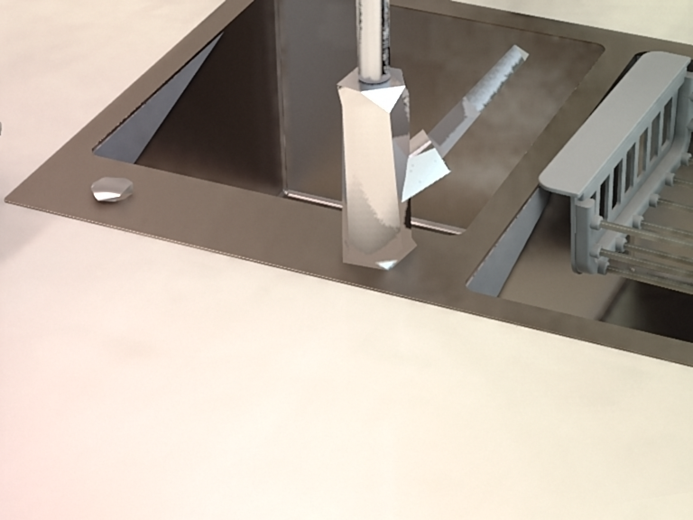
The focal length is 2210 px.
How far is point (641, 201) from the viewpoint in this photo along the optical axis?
1673 mm

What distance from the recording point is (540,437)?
1.326 m

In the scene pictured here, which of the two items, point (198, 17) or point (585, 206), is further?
point (198, 17)

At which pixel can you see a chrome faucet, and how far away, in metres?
[390, 180], 1.446 metres

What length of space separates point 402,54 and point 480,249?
1.220 feet

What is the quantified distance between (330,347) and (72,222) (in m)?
0.239

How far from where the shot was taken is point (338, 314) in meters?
1.440

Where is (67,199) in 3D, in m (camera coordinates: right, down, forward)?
(-0.197, -0.042, 1.564)

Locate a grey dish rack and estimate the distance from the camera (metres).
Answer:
(577, 165), 1.585 metres

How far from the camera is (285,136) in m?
1.923

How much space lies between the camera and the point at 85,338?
4.670 ft

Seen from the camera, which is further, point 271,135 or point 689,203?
point 271,135

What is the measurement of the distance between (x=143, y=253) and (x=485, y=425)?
0.978ft

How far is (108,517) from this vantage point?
1273 millimetres

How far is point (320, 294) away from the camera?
4.790 ft

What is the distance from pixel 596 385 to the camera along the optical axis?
1.369m

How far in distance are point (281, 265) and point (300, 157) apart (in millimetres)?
452

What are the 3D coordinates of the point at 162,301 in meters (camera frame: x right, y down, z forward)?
(-0.121, 0.028, 1.457)

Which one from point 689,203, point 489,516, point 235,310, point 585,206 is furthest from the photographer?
point 689,203
